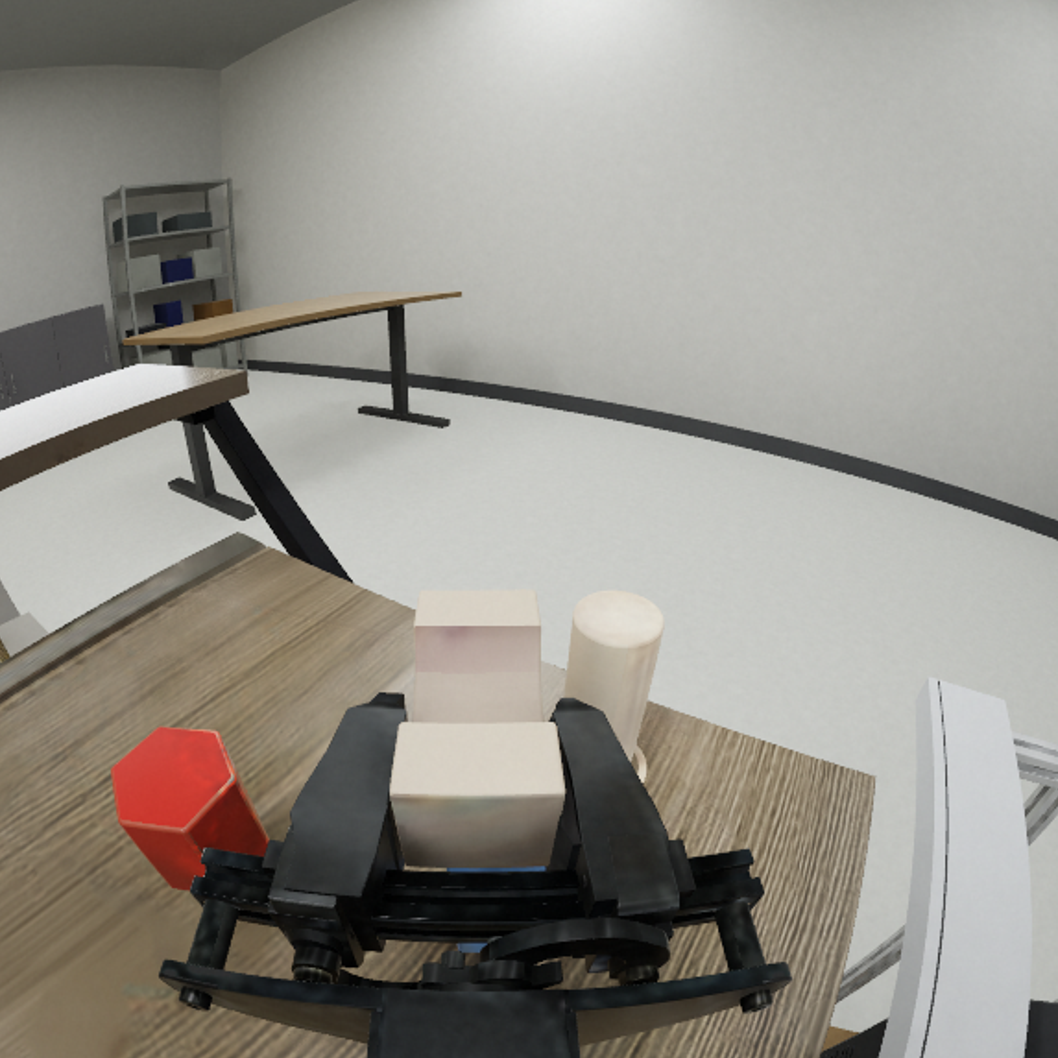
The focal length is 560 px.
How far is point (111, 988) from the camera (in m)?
0.121
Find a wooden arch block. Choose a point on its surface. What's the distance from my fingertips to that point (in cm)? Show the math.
Where the fingertips would meet: at (477, 733), depth ≈ 12.0 cm
Wooden arch block: at (447, 781), depth ≈ 8.7 cm
Ahead = object depth − fingertip depth = 8.7 − 12.0 = -3.3 cm
Right of the fingertips ≈ -0.5 cm
Down from the fingertips ≈ -0.3 cm
Total distance = √(ahead² + right² + down²) = √((-3.3)² + (-0.5)² + (-0.3)²) = 3.4 cm
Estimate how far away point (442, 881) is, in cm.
8.3
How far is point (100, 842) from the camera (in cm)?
17.4
